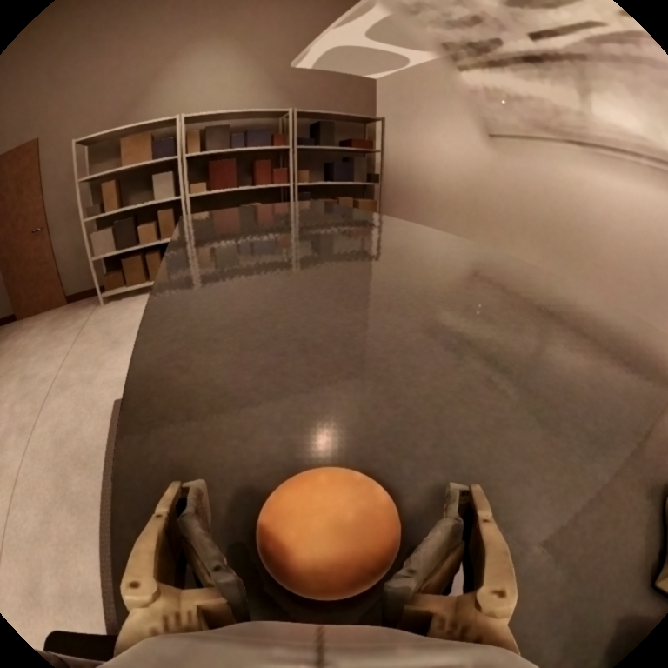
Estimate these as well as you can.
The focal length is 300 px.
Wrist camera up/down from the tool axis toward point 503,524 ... down
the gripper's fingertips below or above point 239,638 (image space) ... above
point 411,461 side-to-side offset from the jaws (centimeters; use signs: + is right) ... 5.7
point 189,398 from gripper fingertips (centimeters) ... 17.2
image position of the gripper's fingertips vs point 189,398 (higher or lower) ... lower
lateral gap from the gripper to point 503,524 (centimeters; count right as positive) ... 10.9
